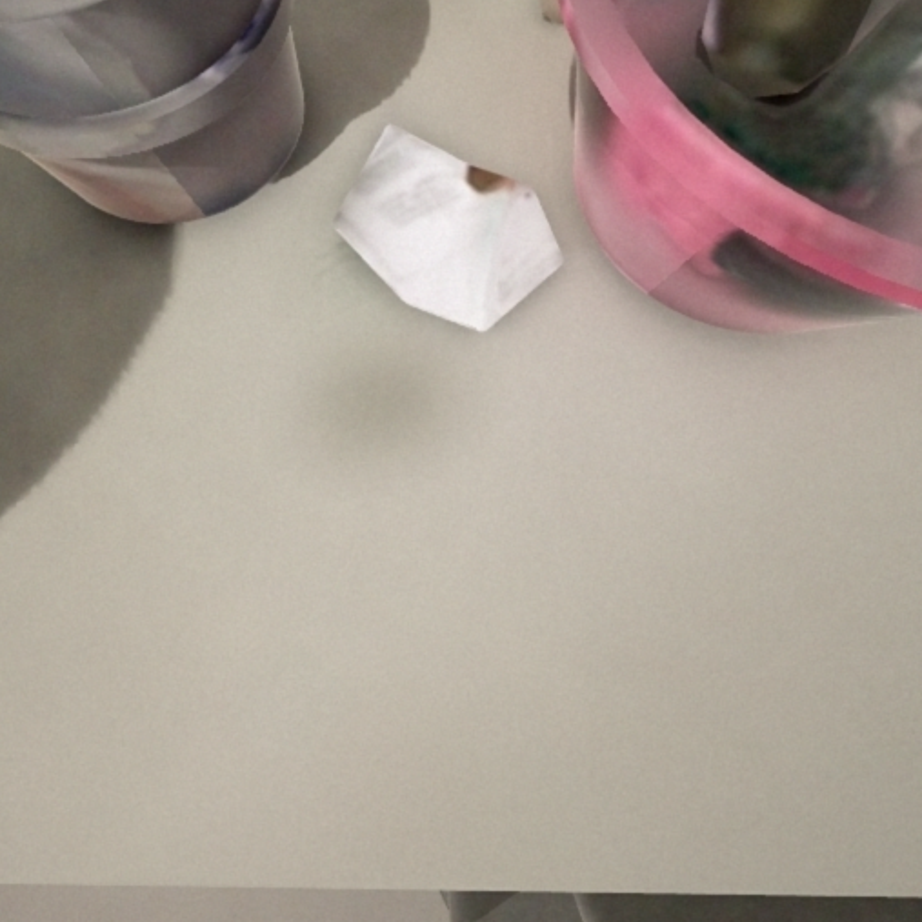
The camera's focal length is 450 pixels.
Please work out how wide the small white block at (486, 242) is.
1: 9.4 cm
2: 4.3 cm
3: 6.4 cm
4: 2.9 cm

3

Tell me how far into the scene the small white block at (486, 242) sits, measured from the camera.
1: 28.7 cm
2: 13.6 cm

2

